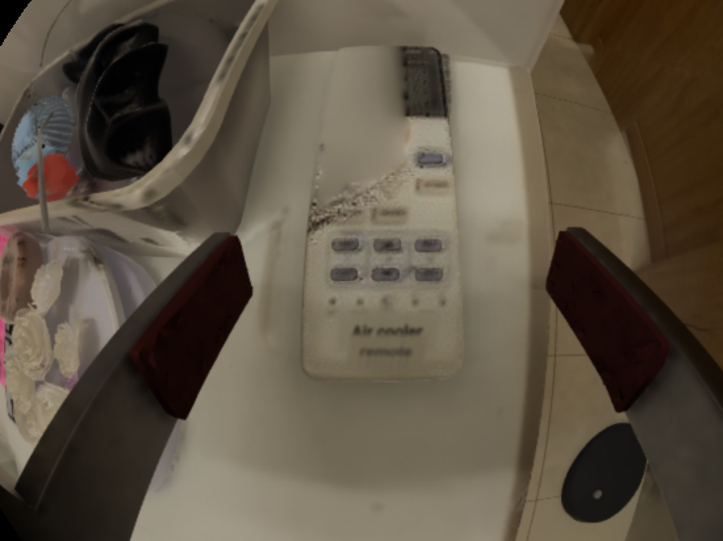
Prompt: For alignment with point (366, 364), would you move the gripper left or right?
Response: From what I can see, left.

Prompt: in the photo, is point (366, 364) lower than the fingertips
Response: Yes.

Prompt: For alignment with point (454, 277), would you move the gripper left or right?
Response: From what I can see, right.

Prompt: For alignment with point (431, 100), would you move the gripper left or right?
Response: From what I can see, right.

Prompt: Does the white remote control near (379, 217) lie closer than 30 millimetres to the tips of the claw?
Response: No.

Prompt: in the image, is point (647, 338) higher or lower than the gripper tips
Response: In the image, point (647, 338) appears lower than the gripper tips.

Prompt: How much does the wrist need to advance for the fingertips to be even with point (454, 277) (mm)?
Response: Point (454, 277): 28 millimetres.

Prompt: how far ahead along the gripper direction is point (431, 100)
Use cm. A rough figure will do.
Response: Point (431, 100) is 8 centimetres ahead.

